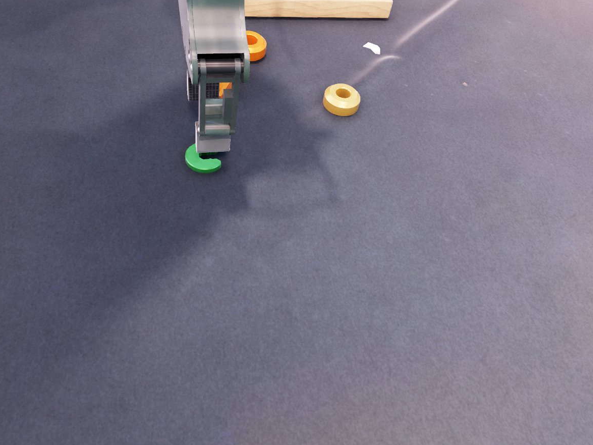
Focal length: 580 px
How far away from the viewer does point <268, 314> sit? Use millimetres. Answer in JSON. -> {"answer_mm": 302}
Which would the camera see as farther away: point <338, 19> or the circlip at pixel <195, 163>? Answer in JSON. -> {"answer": "point <338, 19>"}
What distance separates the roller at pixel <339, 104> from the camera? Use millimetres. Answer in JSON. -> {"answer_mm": 395}
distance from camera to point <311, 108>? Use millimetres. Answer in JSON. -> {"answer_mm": 406}
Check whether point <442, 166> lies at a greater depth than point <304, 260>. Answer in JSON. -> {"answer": true}
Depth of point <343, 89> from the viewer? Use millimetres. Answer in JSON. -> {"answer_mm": 406}
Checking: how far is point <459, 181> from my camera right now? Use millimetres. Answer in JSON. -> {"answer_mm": 382}
